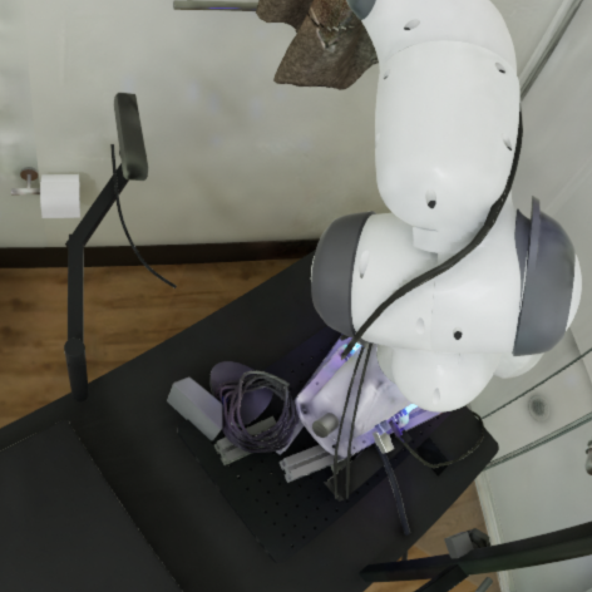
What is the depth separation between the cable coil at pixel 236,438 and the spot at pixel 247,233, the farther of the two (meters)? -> 0.997 metres
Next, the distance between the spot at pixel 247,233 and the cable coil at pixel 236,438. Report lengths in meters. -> 1.094 metres
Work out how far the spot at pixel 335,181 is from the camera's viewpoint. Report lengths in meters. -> 1.755 metres
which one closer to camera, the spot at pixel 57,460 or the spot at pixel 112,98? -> The spot at pixel 57,460
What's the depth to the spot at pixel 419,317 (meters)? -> 0.416 metres
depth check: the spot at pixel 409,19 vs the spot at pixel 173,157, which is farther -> The spot at pixel 173,157
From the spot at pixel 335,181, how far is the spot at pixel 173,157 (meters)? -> 0.537 metres
